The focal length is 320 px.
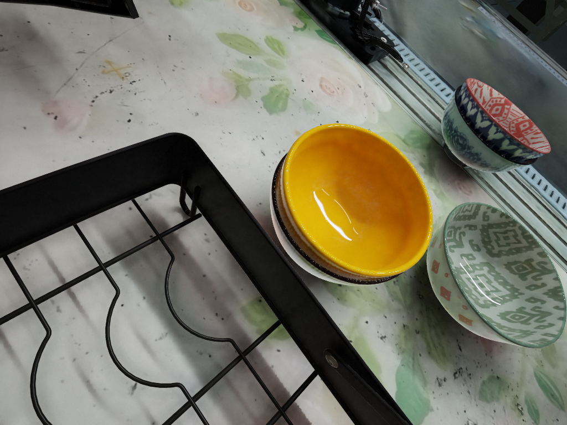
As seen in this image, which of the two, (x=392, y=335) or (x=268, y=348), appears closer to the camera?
(x=268, y=348)

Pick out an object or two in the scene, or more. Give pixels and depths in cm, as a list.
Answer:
- black dish rack [39,199]: 15.5 cm
- grey patterned bowl [487,273]: 30.1 cm

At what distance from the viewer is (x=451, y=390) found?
0.25 m

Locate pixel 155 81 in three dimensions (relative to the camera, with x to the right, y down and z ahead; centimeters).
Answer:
(-11.7, -12.1, 29.5)

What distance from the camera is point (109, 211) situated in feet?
0.74

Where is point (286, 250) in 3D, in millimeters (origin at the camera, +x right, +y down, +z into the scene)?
(2, 25, 213)

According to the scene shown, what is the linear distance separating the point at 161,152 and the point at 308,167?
4.24 inches

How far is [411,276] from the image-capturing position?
0.29m

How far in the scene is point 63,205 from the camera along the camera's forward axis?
17.1 cm

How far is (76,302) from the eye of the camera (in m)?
0.19

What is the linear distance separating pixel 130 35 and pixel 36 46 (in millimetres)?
79

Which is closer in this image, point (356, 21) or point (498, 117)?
point (498, 117)

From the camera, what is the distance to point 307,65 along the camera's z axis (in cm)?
38.7

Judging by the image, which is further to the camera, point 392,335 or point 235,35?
point 235,35

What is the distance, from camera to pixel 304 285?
0.545 feet

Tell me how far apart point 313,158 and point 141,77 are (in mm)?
178

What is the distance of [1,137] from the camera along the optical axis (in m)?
0.22

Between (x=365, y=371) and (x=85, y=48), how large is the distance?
337mm
